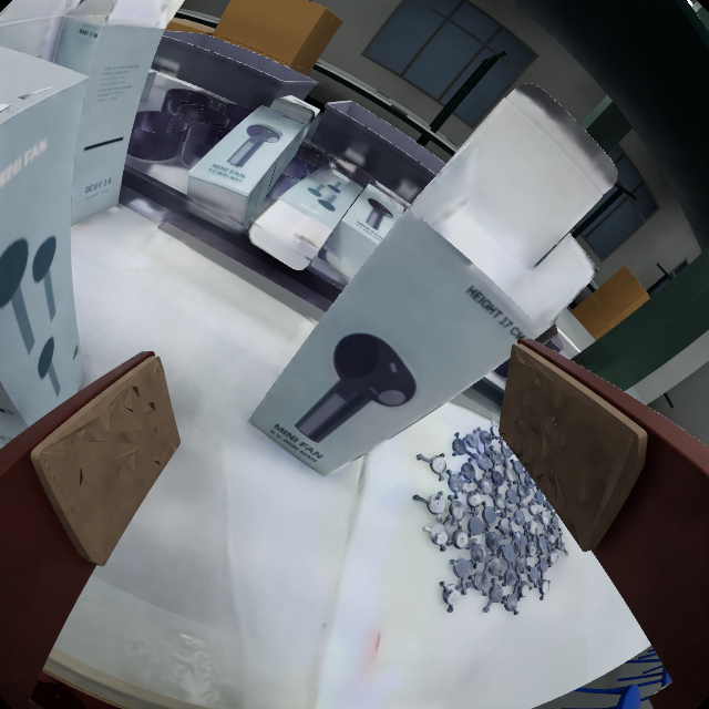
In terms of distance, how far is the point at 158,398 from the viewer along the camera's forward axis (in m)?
0.06

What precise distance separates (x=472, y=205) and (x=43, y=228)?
184mm

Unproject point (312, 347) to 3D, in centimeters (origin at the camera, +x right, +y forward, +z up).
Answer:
(-2.0, 15.9, 0.3)

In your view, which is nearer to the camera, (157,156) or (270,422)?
(270,422)

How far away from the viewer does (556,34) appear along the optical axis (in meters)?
0.30

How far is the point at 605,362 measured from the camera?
0.995 feet

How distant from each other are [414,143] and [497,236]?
2.807ft

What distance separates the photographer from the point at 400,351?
144 millimetres

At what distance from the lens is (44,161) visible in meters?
0.06

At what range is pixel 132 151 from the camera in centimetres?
32.0

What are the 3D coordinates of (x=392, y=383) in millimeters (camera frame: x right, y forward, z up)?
(18, 157, -14)

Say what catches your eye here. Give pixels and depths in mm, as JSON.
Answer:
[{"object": "blue box", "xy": [261, 157], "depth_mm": 312}, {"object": "open box", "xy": [502, 222], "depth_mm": 150}, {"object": "flapped box", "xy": [320, 201], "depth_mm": 368}]

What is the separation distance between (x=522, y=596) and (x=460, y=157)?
14.70 inches

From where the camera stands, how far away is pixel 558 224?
0.14 metres

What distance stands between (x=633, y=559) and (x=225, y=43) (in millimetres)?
1180

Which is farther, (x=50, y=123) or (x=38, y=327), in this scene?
(x=38, y=327)

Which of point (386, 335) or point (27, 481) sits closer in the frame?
point (27, 481)

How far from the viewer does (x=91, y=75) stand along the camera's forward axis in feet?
0.41
